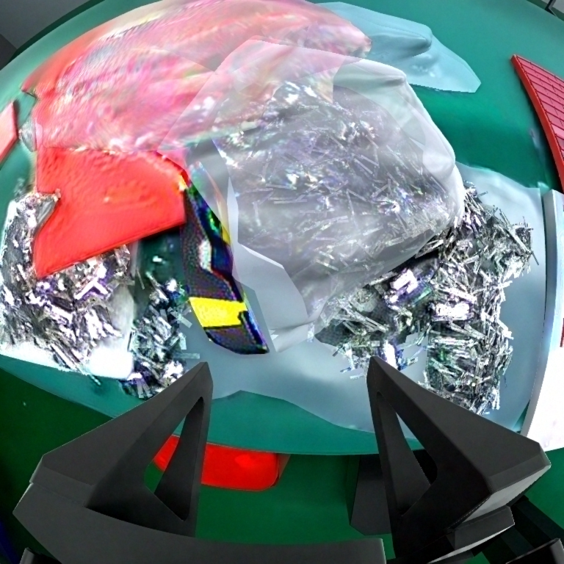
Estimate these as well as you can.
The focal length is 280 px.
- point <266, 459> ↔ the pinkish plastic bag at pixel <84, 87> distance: 726 millimeters
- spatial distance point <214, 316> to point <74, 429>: 1546 millimeters
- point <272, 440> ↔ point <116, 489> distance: 225 millimeters
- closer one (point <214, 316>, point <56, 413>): point <214, 316>
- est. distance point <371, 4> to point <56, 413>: 2020 millimeters
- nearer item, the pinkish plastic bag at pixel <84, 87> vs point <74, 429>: the pinkish plastic bag at pixel <84, 87>
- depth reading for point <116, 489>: 40 millimeters
